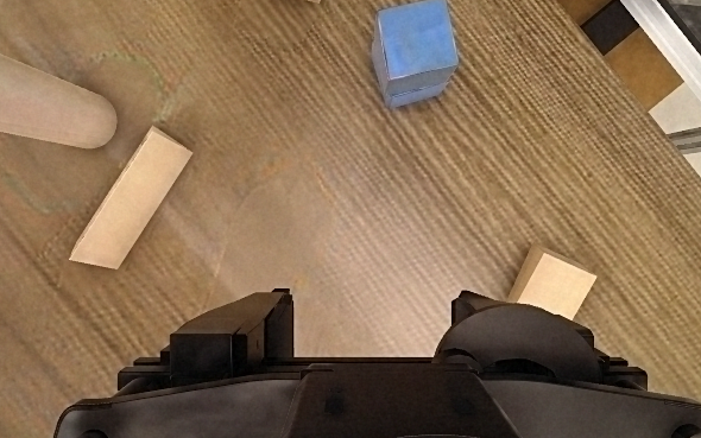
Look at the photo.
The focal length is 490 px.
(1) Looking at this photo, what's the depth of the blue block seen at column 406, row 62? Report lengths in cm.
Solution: Its depth is about 19.9 centimetres.
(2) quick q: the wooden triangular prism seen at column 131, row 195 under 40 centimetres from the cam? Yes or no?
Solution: Yes
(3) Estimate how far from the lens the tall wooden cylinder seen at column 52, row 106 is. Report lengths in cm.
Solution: Roughly 20.5 centimetres.
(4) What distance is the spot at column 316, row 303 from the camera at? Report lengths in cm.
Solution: Looks like 26.2 centimetres.
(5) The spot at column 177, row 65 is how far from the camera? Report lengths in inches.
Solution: I'd estimate 10.2 inches.
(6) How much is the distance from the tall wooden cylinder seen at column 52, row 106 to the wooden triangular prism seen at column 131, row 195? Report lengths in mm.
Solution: Around 55 millimetres, point to point.
